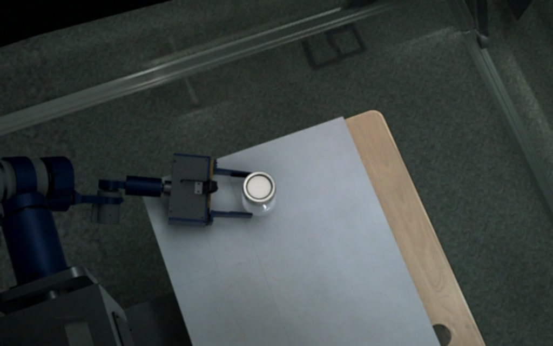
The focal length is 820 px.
Range to the clear glass jar in m?
Around 1.83 m.
Not the length, the width: how wide is the silver metal lid in m?
Around 0.07 m.
